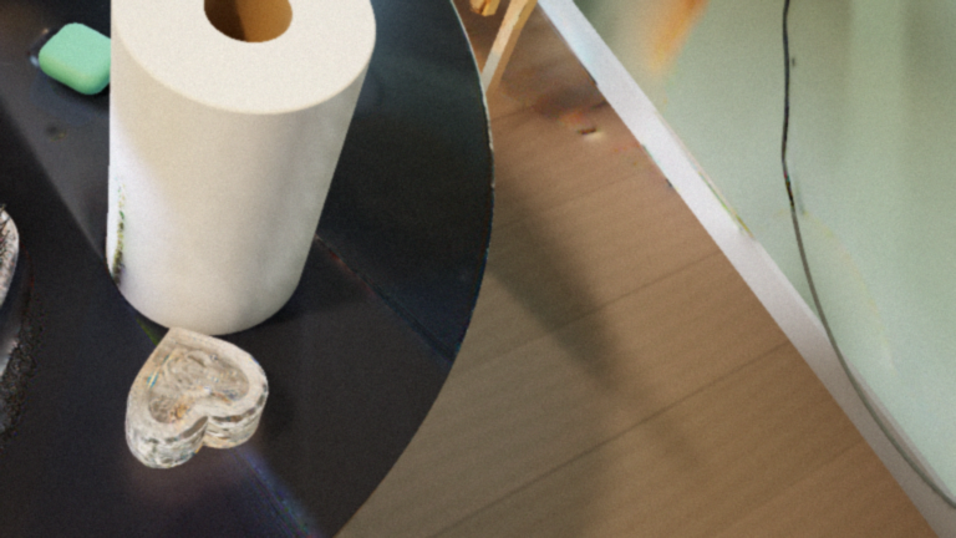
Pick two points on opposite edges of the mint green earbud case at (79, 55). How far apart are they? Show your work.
True size ≈ 4.5 cm
Opposite edges: (65, 84), (94, 29)
Apparent size = √((94 - 65)² + (84 - 29)²) = 62 px
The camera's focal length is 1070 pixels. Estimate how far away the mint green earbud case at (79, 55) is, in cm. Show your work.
Depth = focal length · true size / apparent size = 1070 · 4.5 / 62 = 77.7 cm
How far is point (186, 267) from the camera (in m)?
0.598
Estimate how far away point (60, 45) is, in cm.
72.8
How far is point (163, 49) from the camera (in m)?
0.488
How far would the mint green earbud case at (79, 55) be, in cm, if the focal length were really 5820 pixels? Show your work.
Depth = focal length · true size / apparent size = 5820 · 4.5 / 62 = 422.4 cm
